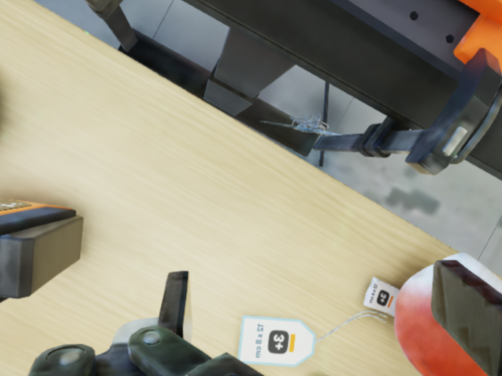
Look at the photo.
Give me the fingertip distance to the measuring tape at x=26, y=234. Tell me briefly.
13.6 cm.
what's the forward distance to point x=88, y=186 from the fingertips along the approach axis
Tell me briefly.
Approx. 13.0 cm.
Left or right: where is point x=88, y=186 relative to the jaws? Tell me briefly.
Easy: left.
